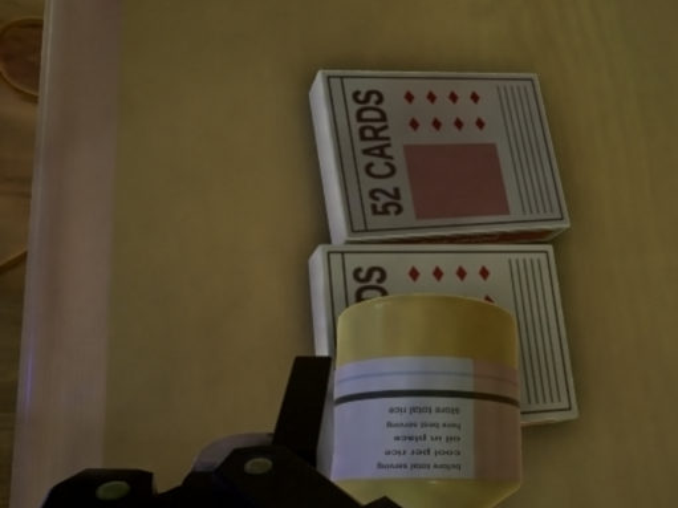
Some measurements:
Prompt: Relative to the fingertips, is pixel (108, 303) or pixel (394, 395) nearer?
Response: pixel (394, 395)

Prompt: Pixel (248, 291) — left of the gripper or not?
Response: yep

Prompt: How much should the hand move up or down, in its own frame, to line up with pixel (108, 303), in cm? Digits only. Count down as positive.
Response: 1.6

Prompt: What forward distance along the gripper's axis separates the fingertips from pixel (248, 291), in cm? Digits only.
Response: 10.8

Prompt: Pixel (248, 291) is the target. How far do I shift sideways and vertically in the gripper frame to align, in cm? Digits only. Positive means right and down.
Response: (-8.3, 1.8)

